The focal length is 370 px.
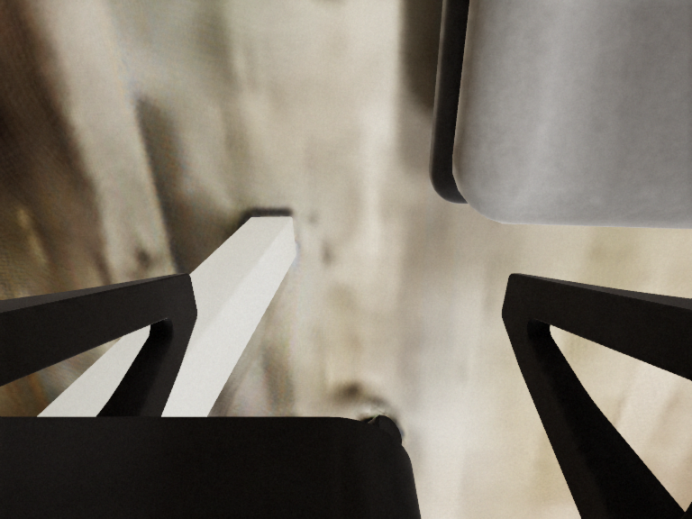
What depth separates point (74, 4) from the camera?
377 mm

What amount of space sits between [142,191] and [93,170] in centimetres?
6.3

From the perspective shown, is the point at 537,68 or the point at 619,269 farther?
the point at 619,269

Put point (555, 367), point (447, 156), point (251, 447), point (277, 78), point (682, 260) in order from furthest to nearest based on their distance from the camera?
1. point (682, 260)
2. point (277, 78)
3. point (447, 156)
4. point (555, 367)
5. point (251, 447)

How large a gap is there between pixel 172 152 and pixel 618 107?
16.50 inches

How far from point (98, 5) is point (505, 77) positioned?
0.413 metres

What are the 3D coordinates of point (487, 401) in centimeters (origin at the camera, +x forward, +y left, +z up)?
(53.0, -20.3, -20.3)

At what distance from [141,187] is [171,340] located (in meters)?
0.427

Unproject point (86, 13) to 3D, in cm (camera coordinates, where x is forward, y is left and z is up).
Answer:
(37.9, 26.6, 25.2)

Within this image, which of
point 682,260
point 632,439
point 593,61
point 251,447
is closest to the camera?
point 251,447

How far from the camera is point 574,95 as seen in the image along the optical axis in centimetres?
18.4

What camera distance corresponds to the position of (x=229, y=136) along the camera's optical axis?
0.415 m

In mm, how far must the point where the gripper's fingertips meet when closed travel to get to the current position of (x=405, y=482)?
84

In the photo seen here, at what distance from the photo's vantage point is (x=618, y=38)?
0.565 ft

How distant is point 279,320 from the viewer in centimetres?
51.0

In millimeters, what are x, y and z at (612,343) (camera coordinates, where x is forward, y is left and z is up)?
(65, -47, -15)

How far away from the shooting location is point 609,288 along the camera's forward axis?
0.072 metres

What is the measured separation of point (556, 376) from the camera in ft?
0.280

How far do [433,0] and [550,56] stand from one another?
0.717ft

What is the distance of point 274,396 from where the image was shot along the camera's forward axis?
0.569 m

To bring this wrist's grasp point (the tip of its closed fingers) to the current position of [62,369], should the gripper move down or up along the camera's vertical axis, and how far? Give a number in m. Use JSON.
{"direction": "down", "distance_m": 0.167}

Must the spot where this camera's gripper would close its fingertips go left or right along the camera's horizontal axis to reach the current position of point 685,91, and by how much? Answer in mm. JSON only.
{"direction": "right", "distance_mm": 162}

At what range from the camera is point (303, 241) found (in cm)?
45.8

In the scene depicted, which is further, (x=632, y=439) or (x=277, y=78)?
(x=632, y=439)

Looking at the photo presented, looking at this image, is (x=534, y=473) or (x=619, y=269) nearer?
(x=619, y=269)

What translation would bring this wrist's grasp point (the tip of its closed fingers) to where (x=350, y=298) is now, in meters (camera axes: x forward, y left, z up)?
(0.378, -0.004, -0.041)

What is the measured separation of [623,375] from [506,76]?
18.91 inches
